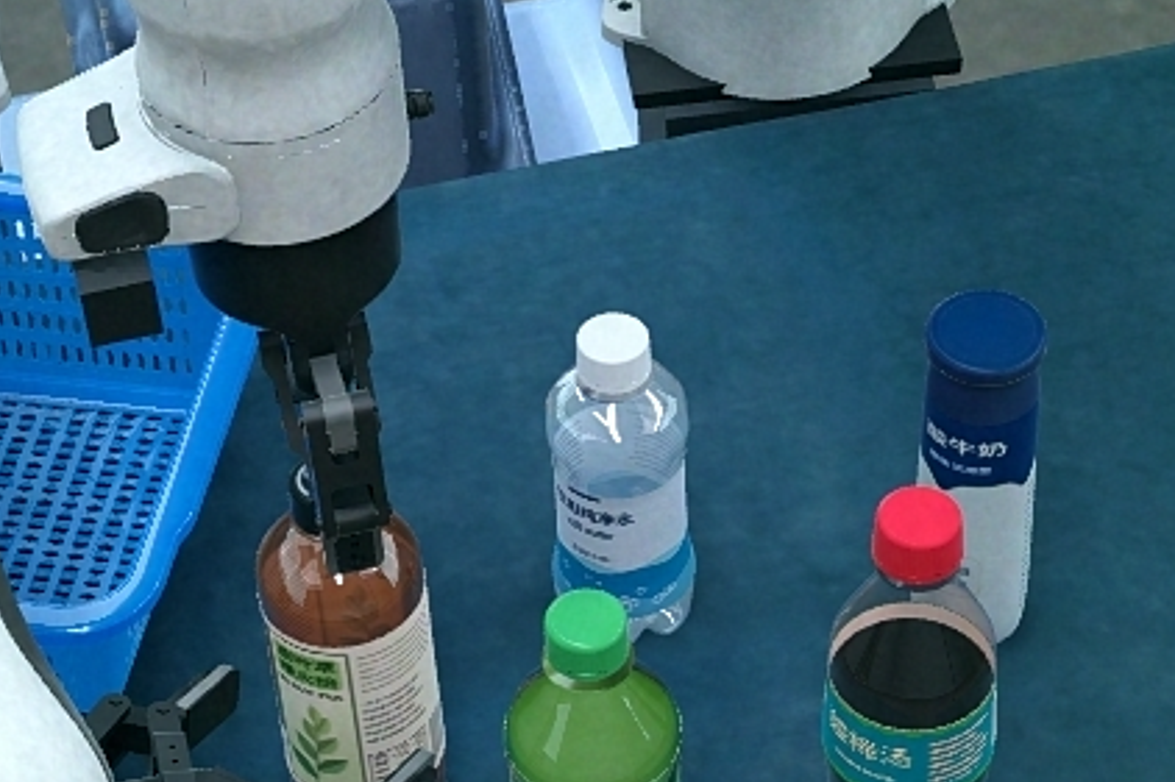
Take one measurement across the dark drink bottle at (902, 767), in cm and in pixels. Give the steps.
True size: about 6.1 cm
Edge pixels: (824, 761), (987, 775)
Size in the image = sqrt((987 - 824)^2 + (775 - 761)^2) = 164 px
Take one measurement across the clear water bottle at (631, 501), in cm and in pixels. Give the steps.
True size: about 5.4 cm
Edge pixels: (557, 504), (684, 499)
Size in the image = sqrt((684 - 557)^2 + (504 - 499)^2) = 127 px
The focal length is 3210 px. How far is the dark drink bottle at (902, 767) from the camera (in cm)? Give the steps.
Depth = focal length * true size / size in the image = 3210 * 6.1 / 164 = 119.4 cm
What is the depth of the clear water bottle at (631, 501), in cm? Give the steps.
Depth = focal length * true size / size in the image = 3210 * 5.4 / 127 = 136.5 cm
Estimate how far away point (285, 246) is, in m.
1.081
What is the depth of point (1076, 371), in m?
1.505
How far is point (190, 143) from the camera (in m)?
1.047
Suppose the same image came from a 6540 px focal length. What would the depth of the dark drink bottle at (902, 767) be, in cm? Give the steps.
Depth = focal length * true size / size in the image = 6540 * 6.1 / 164 = 243.3 cm
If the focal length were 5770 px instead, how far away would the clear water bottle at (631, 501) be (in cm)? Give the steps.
Depth = focal length * true size / size in the image = 5770 * 5.4 / 127 = 245.3 cm
